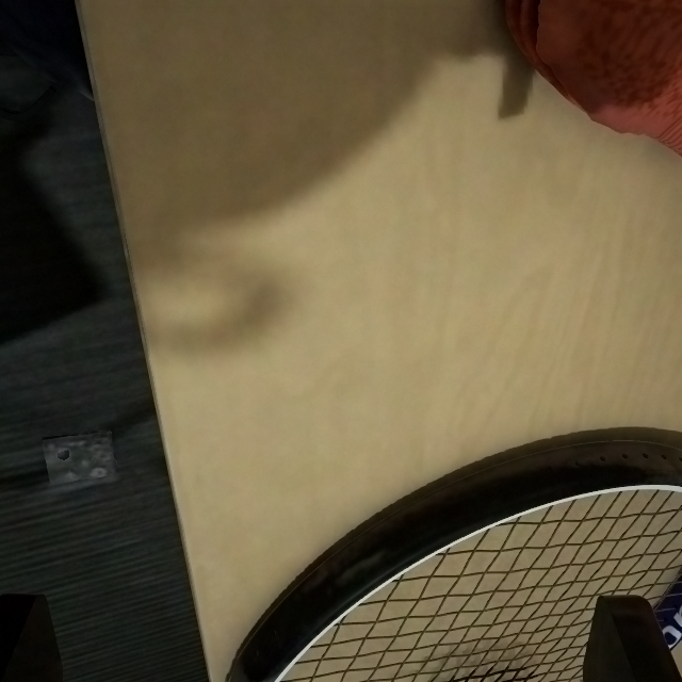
Query: Tell me how far into the scene the tennis racket seen at column 438, row 524 sits, measured from the camera. (Unit: m)
Result: approximately 0.31 m
Query: What depth does the camera see the point at column 171, row 586 at in m?
Result: approximately 1.60 m
Query: In terms of distance to the camera, which is greater: the point at column 476, row 402 or the point at column 70, row 450?
Result: the point at column 70, row 450
